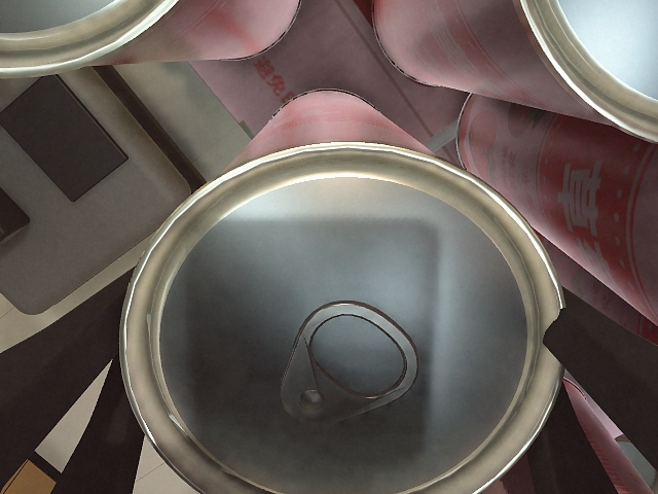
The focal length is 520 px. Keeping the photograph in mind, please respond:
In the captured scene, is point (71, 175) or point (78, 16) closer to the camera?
point (78, 16)

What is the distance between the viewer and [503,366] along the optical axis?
0.316 feet

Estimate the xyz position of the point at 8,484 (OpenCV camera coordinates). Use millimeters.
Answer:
(-847, 627, 1365)

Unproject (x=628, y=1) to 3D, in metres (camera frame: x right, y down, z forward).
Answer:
(0.044, -0.036, 0.076)

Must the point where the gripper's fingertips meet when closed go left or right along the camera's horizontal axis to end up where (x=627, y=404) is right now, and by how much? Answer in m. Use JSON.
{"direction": "right", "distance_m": 0.040}

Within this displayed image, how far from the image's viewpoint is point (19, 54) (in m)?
0.079

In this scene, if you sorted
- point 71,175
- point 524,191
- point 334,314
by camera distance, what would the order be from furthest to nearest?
point 71,175
point 524,191
point 334,314

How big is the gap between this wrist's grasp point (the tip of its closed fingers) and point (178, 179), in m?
0.963

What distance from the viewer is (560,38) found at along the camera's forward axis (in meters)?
0.080

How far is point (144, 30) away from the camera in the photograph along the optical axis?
0.242ft

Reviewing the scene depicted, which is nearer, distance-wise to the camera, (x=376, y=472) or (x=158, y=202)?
(x=376, y=472)

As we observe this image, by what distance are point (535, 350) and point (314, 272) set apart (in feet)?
0.151

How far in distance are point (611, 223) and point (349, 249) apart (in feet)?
0.287

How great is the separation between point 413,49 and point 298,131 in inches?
3.93

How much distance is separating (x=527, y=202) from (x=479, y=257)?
123 mm

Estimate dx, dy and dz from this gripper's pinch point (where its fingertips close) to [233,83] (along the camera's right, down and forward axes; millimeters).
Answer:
(-53, -97, 166)

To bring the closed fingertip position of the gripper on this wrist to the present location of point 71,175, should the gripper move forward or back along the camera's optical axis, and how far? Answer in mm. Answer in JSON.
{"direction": "forward", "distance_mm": 865}

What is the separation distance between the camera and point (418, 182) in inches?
3.38

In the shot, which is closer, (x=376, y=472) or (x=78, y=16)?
(x=78, y=16)

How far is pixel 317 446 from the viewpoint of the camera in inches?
3.92

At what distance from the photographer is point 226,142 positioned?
1.165 meters

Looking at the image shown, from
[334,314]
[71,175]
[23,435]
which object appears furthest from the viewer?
[71,175]

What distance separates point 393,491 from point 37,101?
1038mm

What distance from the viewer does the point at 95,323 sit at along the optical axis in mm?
85

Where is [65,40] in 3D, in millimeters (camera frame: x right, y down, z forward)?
(-40, -31, 79)

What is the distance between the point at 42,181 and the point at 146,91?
294 millimetres

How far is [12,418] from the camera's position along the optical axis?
0.065m
